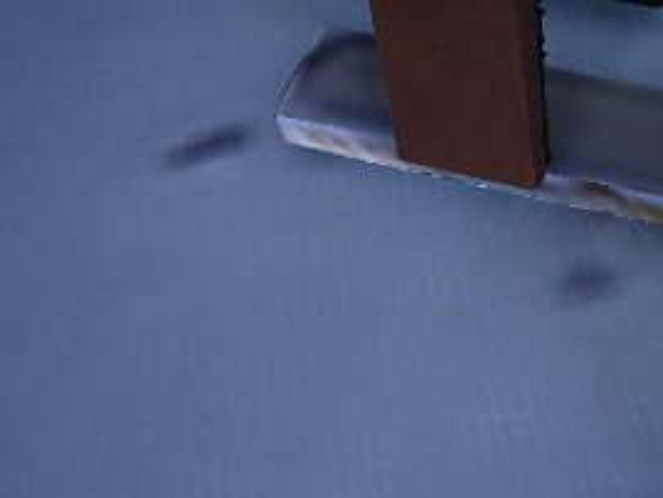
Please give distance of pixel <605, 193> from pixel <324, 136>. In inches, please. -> 2.3 inches.
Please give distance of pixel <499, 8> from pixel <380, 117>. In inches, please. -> 2.6 inches.
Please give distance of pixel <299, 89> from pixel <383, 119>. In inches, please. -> 0.8 inches.
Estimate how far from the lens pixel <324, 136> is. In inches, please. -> 11.9 inches.
